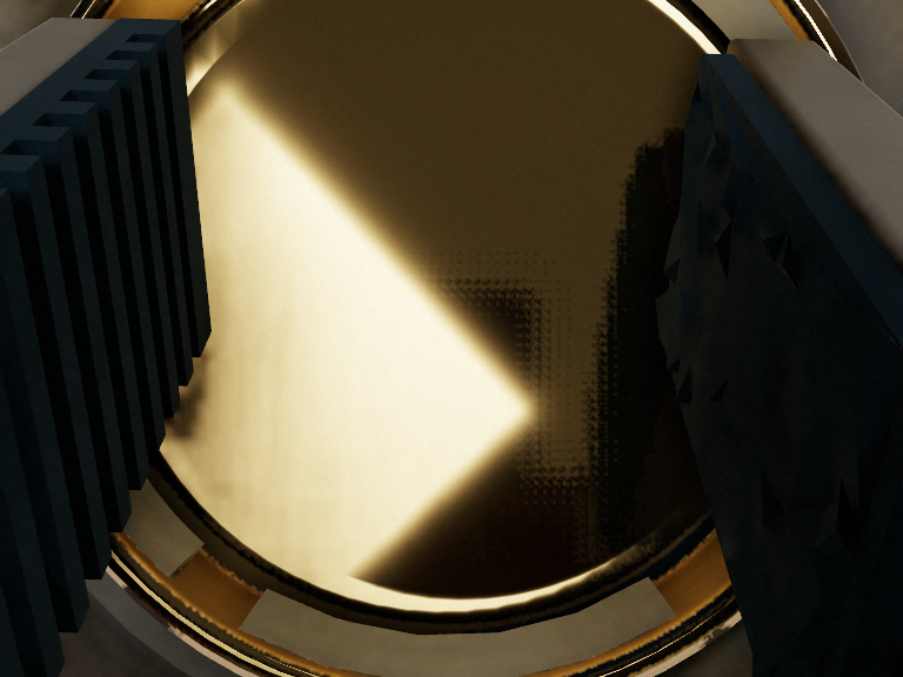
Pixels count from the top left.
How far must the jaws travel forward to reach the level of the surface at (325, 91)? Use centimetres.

1.1

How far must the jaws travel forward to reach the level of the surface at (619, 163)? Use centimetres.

0.8

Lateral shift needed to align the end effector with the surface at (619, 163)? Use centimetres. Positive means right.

1.5

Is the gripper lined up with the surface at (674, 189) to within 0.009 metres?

no

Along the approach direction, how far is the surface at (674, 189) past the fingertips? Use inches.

0.3

